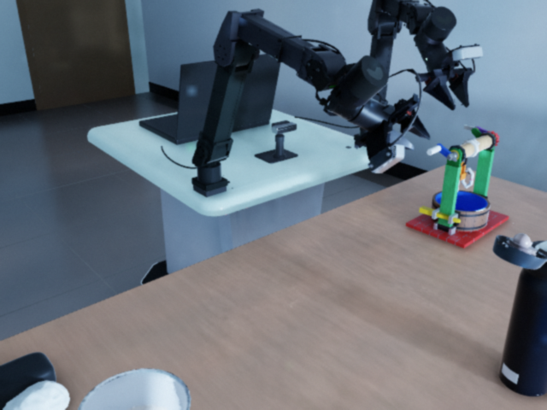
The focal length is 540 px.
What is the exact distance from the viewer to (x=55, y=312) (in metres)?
2.179

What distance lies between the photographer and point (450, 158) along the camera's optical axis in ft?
3.490

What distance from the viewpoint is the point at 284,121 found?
62.00 inches

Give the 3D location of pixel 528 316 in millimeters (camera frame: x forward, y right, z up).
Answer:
(687, 324, -142)

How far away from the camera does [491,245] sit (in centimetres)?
111.1

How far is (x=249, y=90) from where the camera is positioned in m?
1.767

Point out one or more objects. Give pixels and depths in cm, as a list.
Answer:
- wooden cylinder (490, 143): 114.5 cm
- vat (473, 206): 122.1 cm
- green post (451, 190): 110.2 cm

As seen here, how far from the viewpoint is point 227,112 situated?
1.235 meters

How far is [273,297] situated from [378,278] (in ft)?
0.671

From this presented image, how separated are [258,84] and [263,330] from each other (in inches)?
43.13

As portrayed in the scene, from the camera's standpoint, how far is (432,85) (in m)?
1.243

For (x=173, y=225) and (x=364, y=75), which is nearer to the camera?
(x=364, y=75)

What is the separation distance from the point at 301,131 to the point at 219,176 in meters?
0.582

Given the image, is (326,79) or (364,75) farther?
(326,79)

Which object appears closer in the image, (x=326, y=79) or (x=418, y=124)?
(x=326, y=79)

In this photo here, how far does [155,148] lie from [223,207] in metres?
0.455

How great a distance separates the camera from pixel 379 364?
78.8 cm

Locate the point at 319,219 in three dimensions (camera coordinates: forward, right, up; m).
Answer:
(1.225, 0.104, -0.034)
